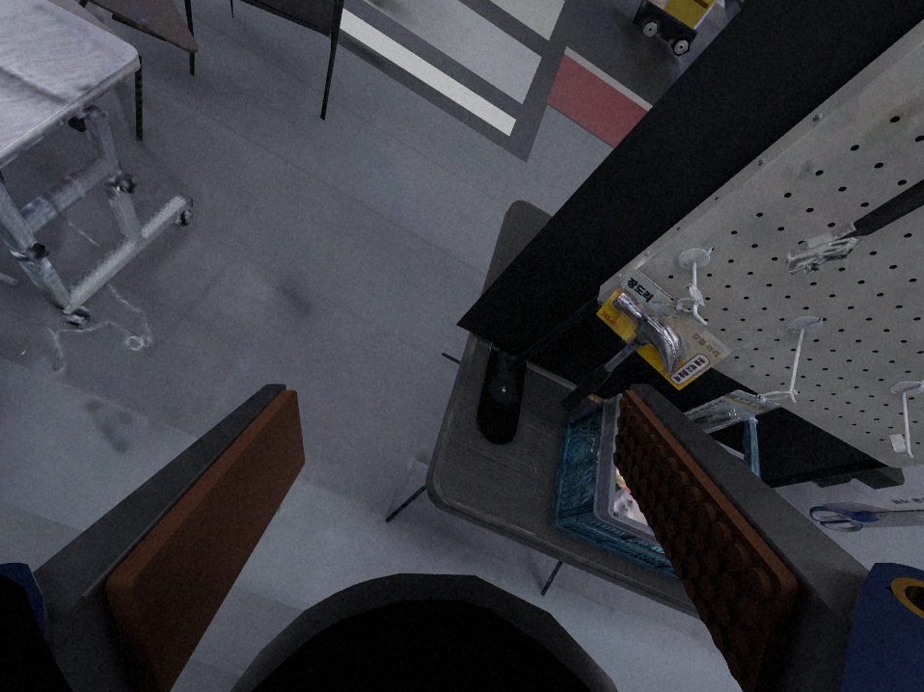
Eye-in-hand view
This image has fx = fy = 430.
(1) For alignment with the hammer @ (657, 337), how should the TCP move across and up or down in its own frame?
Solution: Move 22.5cm to the right and 10.5cm down.
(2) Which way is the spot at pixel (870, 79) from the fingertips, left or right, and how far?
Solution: That's 31.9cm to the right.
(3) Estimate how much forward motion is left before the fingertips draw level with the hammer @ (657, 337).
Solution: Looks like 37.0cm.
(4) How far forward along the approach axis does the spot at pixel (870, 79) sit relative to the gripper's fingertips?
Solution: The spot at pixel (870, 79) is 27.4cm ahead.
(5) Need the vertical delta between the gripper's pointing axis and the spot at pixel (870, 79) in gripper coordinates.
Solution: It's 14.0cm up.
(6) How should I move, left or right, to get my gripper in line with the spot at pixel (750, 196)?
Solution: Right, as far as I can tell.
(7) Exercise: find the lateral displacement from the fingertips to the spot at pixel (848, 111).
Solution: I'd say 31.5cm to the right.
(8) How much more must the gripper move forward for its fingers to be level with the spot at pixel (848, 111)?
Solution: Around 28.4cm forward.
